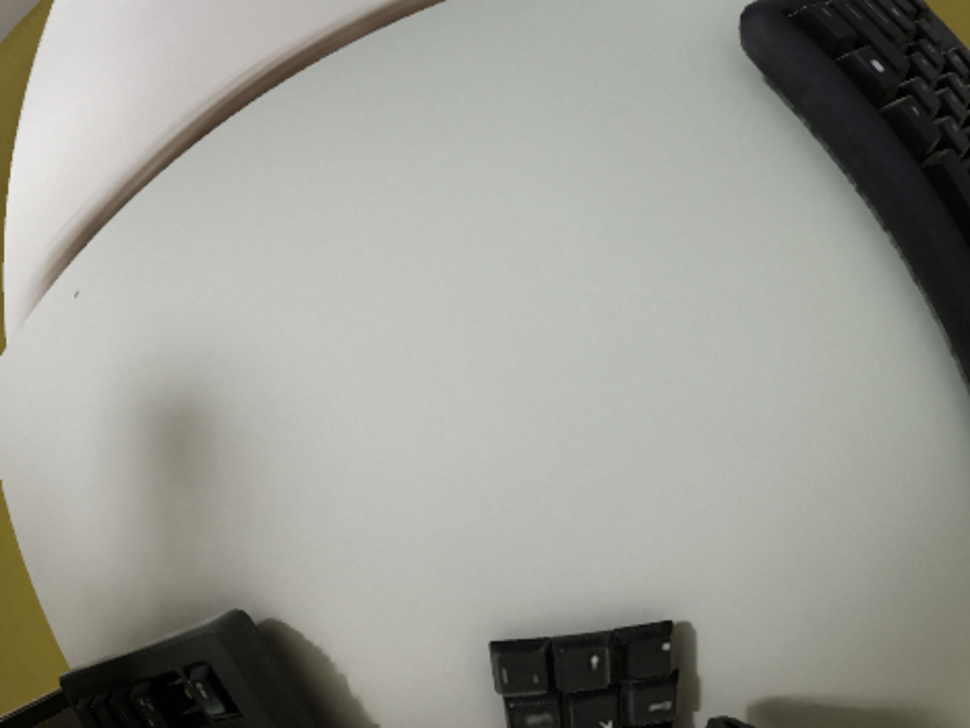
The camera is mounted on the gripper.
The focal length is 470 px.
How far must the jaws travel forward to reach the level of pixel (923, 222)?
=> 1.3 in
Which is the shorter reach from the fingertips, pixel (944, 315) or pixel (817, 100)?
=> pixel (944, 315)
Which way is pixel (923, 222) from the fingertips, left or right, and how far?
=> right: 4.7 in
